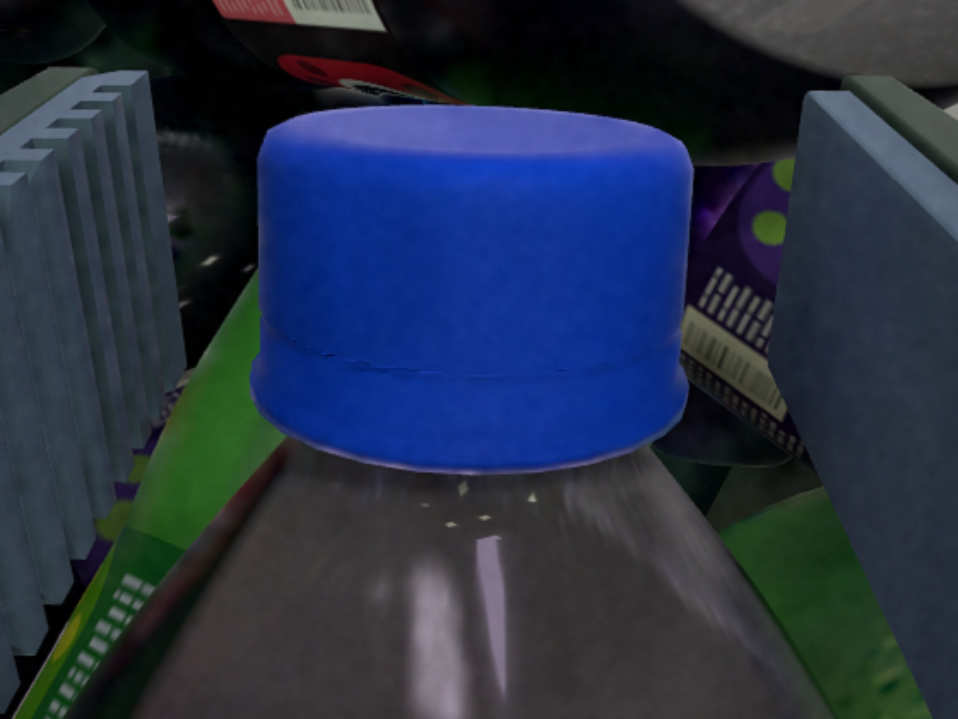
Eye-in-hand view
Query: From the wrist cam's point of view, where is the spot at (x=231, y=351) relative to the gripper's aim, horizontally and vertically? I need it in centimeters.
Result: For the TCP to aim directly at the spot at (x=231, y=351), the required in-plane correction is 5.0 cm to the left and 7.0 cm down.
Query: From the wrist cam's point of view, where is the spot at (x=132, y=495) relative to the gripper's aim, horizontally and vertically? I need it in centimeters.
Result: For the TCP to aim directly at the spot at (x=132, y=495), the required in-plane correction is 8.6 cm to the left and 12.5 cm down.
Query: How far ahead of the fingertips is the spot at (x=231, y=351), measured along the gripper's pointing direction? I need it in centimeters.
Result: The axial distance from the jaws to the spot at (x=231, y=351) is 10.9 cm.
Query: How deep is the spot at (x=132, y=495) relative to the fingertips, in the gripper's pointing direction? I need it in centimeters.
Result: The forward distance from the fingertips along the tool axis to the spot at (x=132, y=495) is 13.8 cm.
